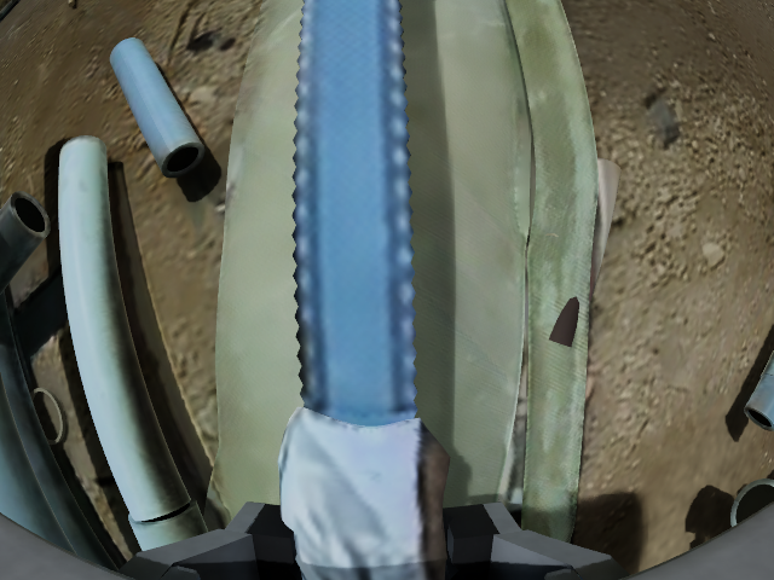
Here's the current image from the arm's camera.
How far are the fingers' ends from the pale pipe at (x=97, y=312)?
A: 0.075 meters
B: 0.135 meters
B
